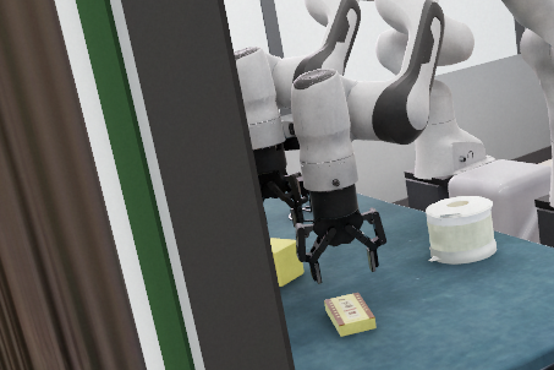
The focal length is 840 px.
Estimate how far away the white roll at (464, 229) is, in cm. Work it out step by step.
Physical size ≈ 12.2 cm
Opposite edges: (429, 231), (492, 228)
Size in the image = √((492 − 429)² + (231 − 228)²) = 63 px
Distance from the camera = focal length × physical size ÷ size in the image = 840 × 12.2 ÷ 63 = 162.7 cm
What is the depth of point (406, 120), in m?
1.279
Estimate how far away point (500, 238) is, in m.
1.694
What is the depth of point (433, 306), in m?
1.415
